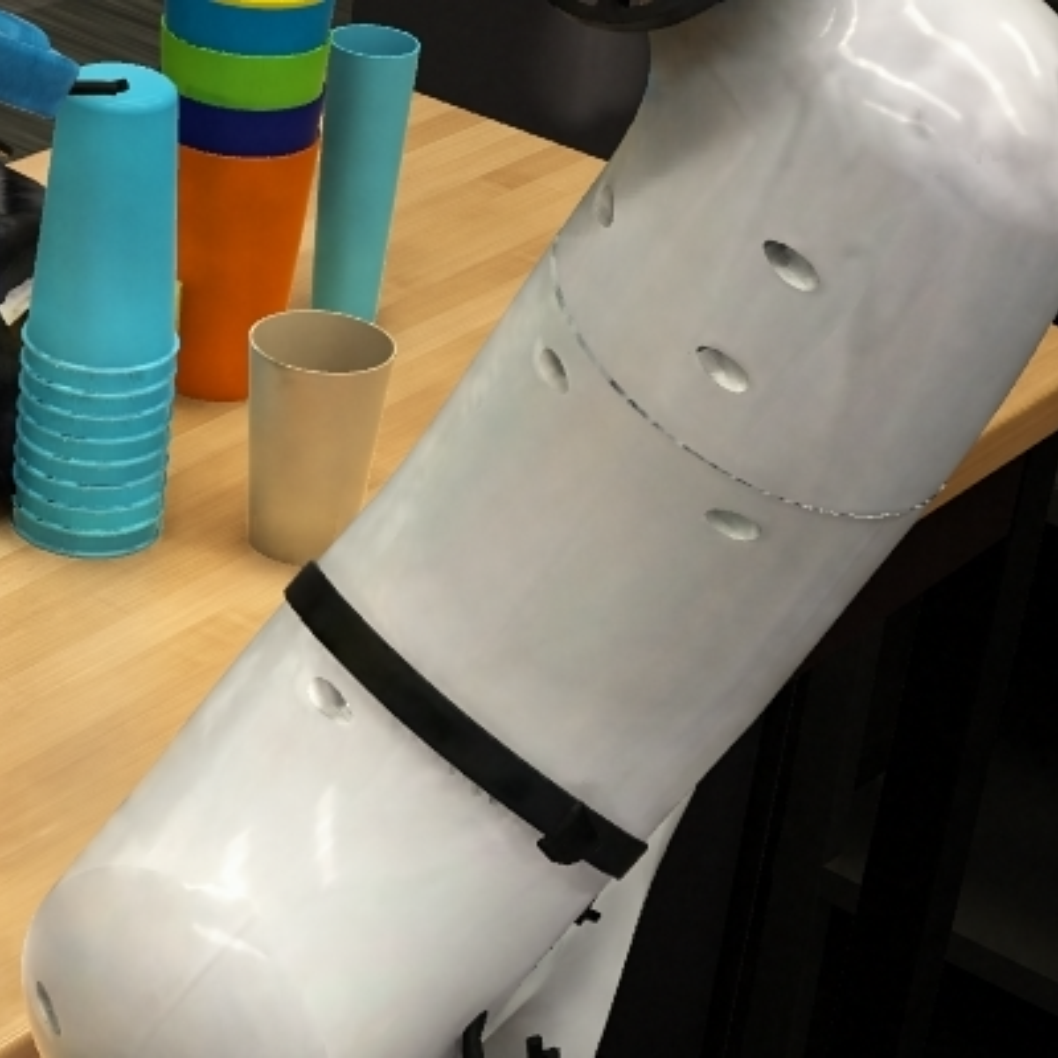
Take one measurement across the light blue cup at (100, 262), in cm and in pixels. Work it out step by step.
Actual span ≈ 14.7 cm
Endpoints: (100, 63), (100, 374)
Span in pixels = 374 − 63 = 311 px
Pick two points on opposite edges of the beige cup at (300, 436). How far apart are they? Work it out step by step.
Actual span ≈ 6.3 cm
Endpoints: (248, 436), (377, 438)
Span in pixels = √((377 − 248)² + (438 − 436)²) = 129 px
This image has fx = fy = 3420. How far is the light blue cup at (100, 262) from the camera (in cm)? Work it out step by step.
Distance = focal length × actual span / span in pixels = 3420 × 14.7 / 311 = 161.7 cm
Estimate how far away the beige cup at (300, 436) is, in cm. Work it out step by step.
Distance = focal length × actual span / span in pixels = 3420 × 6.3 / 129 = 167.0 cm
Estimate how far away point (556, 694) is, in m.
0.817
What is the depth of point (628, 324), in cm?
77.5
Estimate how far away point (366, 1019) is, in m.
0.832
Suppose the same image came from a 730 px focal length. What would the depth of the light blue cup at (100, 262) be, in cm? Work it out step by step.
Distance = focal length × actual span / span in pixels = 730 × 14.7 / 311 = 34.5 cm
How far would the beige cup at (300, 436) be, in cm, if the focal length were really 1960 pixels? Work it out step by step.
Distance = focal length × actual span / span in pixels = 1960 × 6.3 / 129 = 95.7 cm
